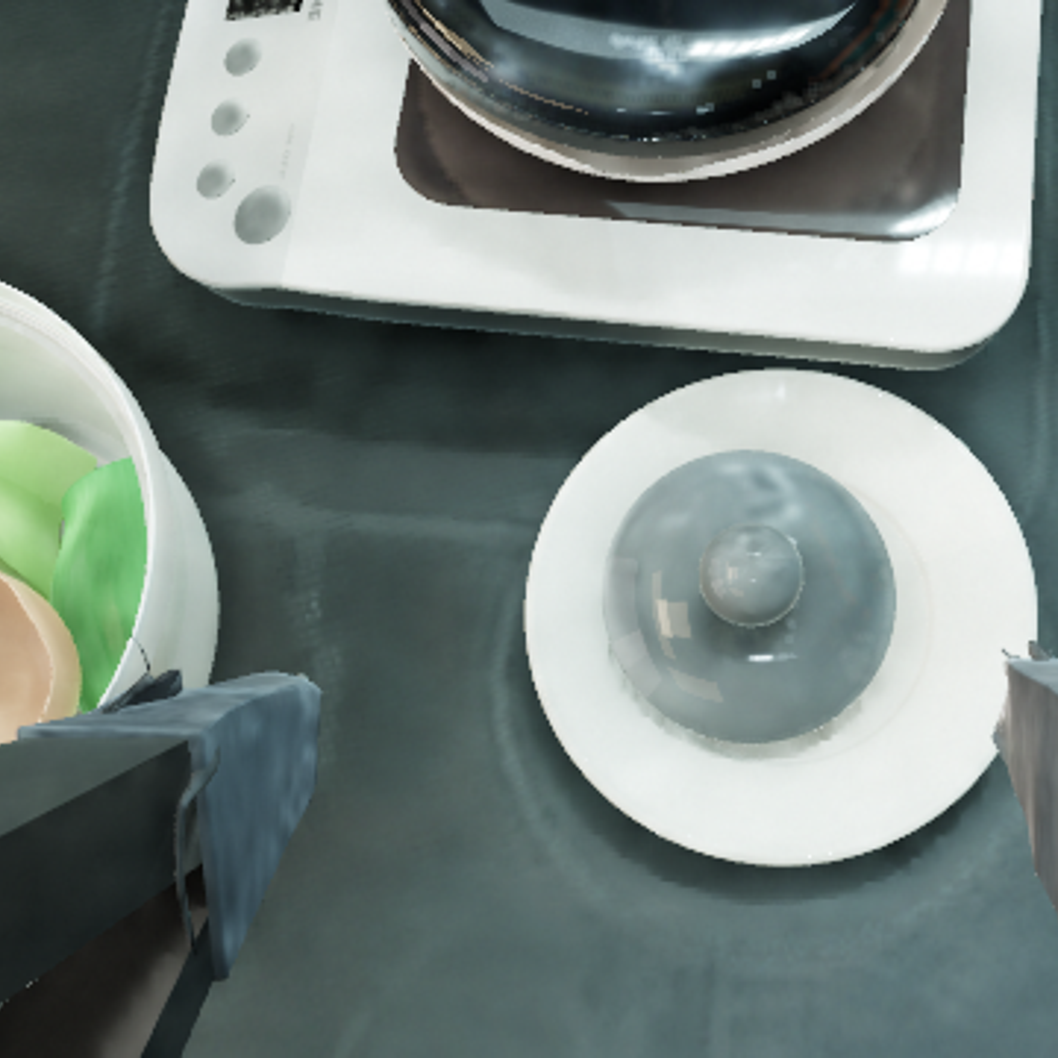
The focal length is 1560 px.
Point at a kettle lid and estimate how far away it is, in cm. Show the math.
Position in the image: (771, 586)
Opposite edges: (602, 596), (895, 596)
Size in the image = 895 − 602 = 293 px
True size ≈ 5.7 cm
Distance from the camera = focal length × true size ÷ size in the image = 1560 × 5.7 ÷ 293 = 30.3 cm
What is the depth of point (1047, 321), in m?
0.335
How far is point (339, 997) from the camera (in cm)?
29.4
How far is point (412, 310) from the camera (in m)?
0.310
